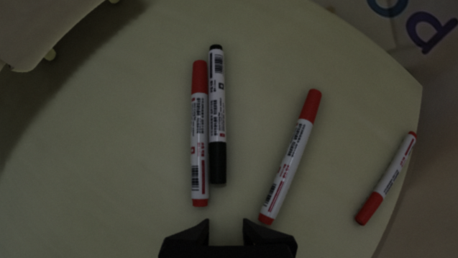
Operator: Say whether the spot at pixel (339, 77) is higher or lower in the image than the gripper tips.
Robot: Higher.
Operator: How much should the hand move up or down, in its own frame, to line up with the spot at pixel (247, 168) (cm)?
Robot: 4.6 centimetres up.
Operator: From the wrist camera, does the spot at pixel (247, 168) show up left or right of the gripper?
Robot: Right.
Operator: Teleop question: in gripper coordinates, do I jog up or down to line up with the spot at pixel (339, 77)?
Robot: Up.
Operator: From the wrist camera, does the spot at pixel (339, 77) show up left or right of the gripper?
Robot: Right.
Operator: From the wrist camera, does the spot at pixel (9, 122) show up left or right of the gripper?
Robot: Left.
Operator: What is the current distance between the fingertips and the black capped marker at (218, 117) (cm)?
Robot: 9.6 centimetres.
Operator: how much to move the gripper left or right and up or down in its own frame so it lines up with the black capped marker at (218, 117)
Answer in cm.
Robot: 0.6 centimetres left and 9.2 centimetres up.
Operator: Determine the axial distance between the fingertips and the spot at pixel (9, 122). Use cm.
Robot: 4.5 centimetres.
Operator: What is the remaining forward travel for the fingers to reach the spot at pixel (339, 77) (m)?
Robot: 0.061 metres.
